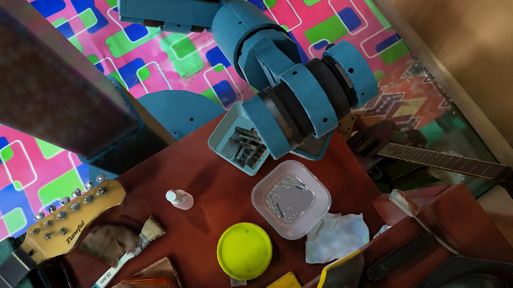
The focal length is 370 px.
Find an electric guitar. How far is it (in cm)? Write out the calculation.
Location: (39, 237)
Endpoints: (47, 215), (71, 250)
Size in pixels = √((71 - 47)² + (250 - 215)²) = 42 px
Actual size ≈ 7.4 cm
Distance from the camera = focal length × actual size / size in pixels = 370 × 7.4 / 42 = 65.2 cm
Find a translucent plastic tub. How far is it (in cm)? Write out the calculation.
Location: (300, 200)
Endpoints: (267, 174), (315, 224)
Size in pixels = √((315 - 267)² + (224 - 174)²) = 69 px
Actual size ≈ 12.0 cm
Distance from the camera = focal length × actual size / size in pixels = 370 × 12.0 / 69 = 64.3 cm
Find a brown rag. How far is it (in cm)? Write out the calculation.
Location: (103, 239)
Endpoints: (102, 259), (121, 224)
Size in pixels = √((121 - 102)² + (259 - 224)²) = 40 px
Actual size ≈ 6.9 cm
Distance from the camera = focal length × actual size / size in pixels = 370 × 6.9 / 40 = 63.8 cm
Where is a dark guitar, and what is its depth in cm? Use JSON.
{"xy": [371, 147], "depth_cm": 131.2}
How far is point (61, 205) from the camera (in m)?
1.537
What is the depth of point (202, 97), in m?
1.339
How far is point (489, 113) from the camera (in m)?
1.516
